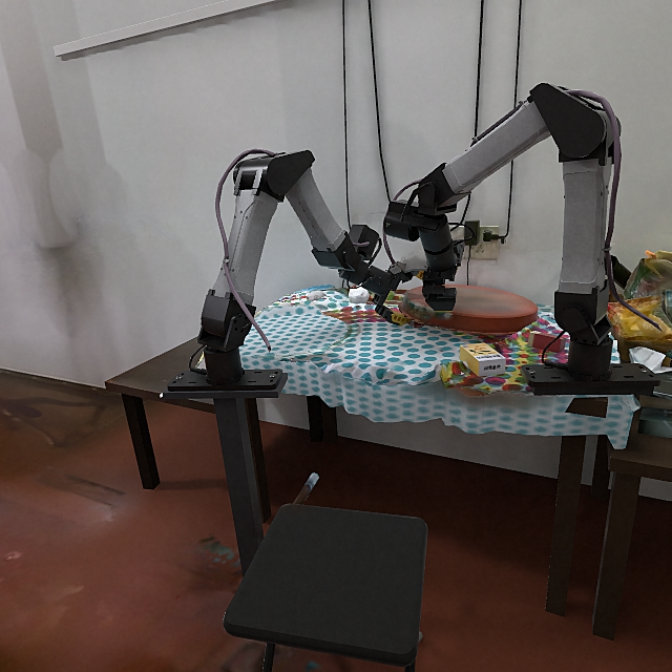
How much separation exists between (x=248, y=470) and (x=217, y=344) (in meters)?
0.264

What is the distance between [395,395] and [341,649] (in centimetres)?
39.5

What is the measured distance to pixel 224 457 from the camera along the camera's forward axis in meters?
0.907

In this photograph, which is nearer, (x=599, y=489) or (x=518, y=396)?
(x=518, y=396)

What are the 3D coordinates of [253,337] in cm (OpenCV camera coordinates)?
(-19.8, 0.4, 116.1)

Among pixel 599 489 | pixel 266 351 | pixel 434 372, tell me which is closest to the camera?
pixel 434 372

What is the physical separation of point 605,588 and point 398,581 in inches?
17.97

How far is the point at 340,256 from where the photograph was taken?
3.326 feet

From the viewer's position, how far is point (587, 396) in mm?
776

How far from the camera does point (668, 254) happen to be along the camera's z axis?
100.6 cm

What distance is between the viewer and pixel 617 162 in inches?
25.26

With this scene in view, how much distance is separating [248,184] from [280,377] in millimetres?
348

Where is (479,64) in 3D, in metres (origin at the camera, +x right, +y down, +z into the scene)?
(0.335, -0.635, 1.129)

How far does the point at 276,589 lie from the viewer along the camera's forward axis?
70.2 centimetres

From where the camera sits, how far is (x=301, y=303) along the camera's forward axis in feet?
4.385

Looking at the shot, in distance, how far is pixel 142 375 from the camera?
1.362m

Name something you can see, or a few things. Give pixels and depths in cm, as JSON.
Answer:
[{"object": "yellow medicine box", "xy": [482, 362], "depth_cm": 85.2}]

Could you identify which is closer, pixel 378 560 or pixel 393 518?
pixel 378 560
